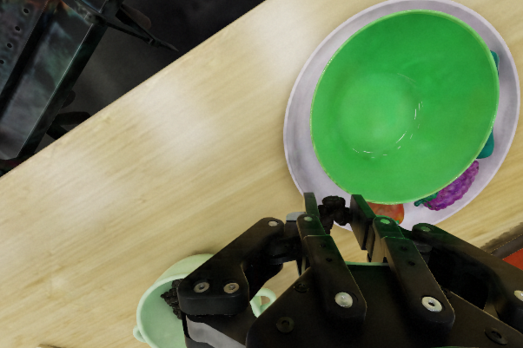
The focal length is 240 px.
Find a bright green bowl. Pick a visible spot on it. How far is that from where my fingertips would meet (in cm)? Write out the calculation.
Where the fingertips would meet: pixel (331, 205), depth ~ 17.2 cm
Bright green bowl: pixel (424, 118), depth ~ 25.7 cm
Ahead = object depth - fingertip depth = 25.7 - 17.2 = 8.5 cm
Right of the fingertips ~ 11.5 cm
Down from the fingertips ~ -8.4 cm
Total distance = sqrt(ahead**2 + right**2 + down**2) = sqrt(8.5**2 + 11.5**2 + (-8.4)**2) = 16.6 cm
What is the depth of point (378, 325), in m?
0.071
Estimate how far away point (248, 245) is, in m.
0.101
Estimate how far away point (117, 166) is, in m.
0.285
